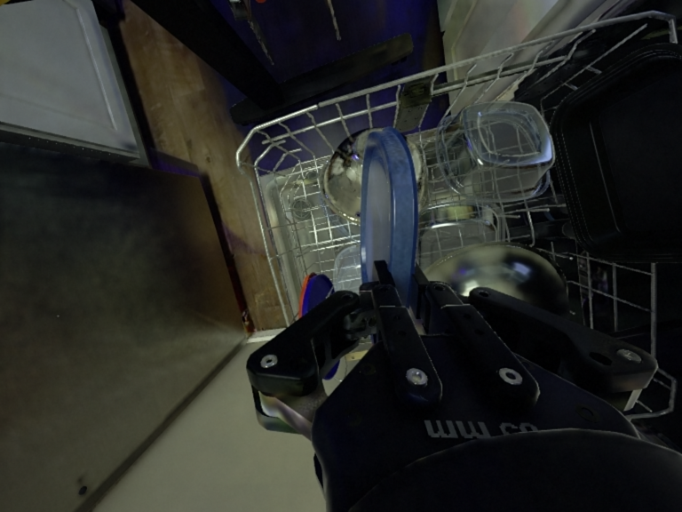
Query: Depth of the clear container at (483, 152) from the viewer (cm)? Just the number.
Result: 36.9
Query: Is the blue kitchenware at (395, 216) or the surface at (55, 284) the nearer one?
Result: blue kitchenware at (395, 216)
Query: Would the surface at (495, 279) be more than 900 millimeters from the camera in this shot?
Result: Nope.
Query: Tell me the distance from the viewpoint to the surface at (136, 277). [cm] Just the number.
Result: 68.9
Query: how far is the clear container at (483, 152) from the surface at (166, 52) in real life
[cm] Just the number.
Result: 130.9
